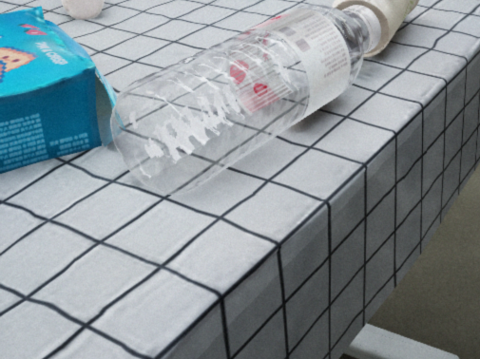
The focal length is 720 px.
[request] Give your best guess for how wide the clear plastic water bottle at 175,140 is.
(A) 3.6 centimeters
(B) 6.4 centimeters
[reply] (B)
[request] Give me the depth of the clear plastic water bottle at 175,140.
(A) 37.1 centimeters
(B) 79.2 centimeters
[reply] (A)
